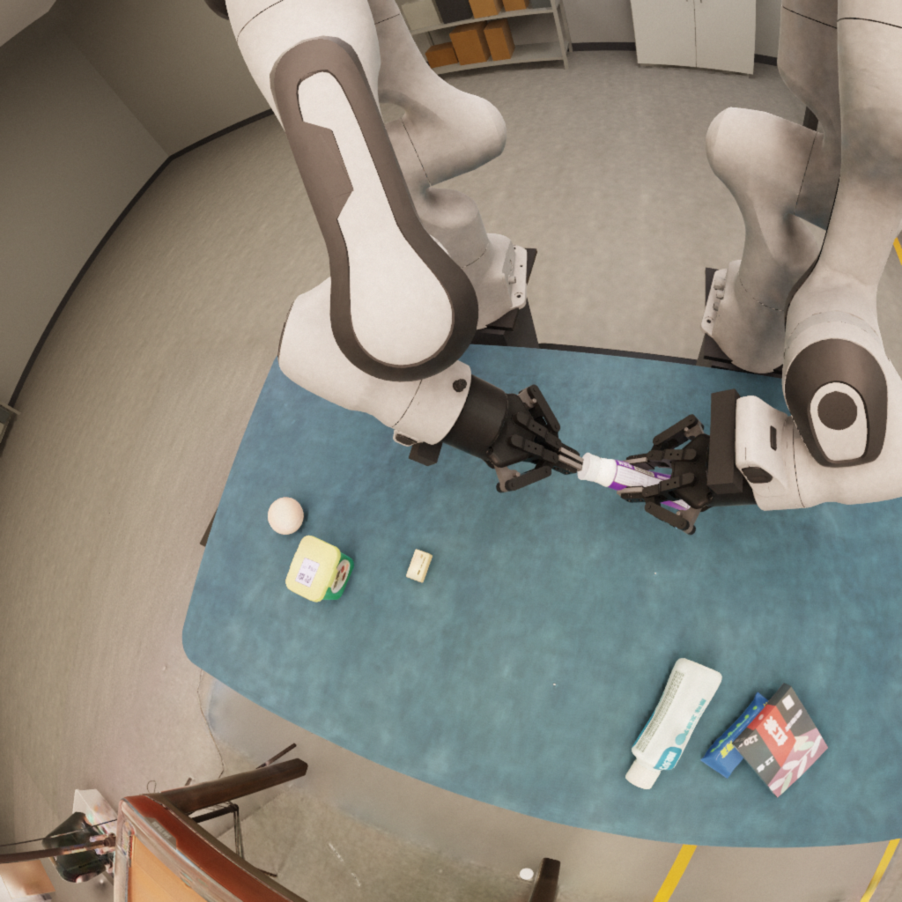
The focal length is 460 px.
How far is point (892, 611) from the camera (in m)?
0.41
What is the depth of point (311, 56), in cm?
20.3
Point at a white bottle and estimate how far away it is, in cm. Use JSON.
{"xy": [690, 687], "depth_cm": 43.4}
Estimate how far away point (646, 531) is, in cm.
58.2
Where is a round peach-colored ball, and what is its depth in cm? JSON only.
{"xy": [288, 519], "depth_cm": 70.7}
